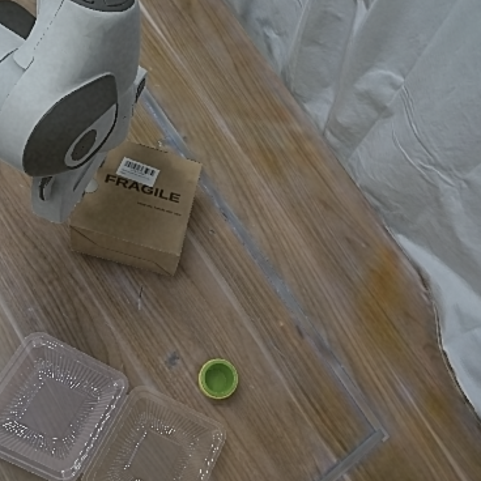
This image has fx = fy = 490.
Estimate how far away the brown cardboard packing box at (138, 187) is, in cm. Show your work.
True size ≈ 17.3 cm
Edge pixels: (118, 262), (149, 147)
Apparent size = √((149 − 118)² + (262 − 147)²) = 119 px
Distance from the camera = focal length × true size / apparent size = 490 × 17.3 / 119 = 71.2 cm
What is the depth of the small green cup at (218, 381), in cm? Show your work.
True size ≈ 5.2 cm
Edge pixels: (218, 359), (218, 397)
Apparent size = 397 − 359 = 38 px
Distance from the camera = focal length × true size / apparent size = 490 × 5.2 / 38 = 67.1 cm
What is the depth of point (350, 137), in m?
0.915
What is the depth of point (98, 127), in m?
0.420
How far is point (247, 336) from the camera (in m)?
0.754
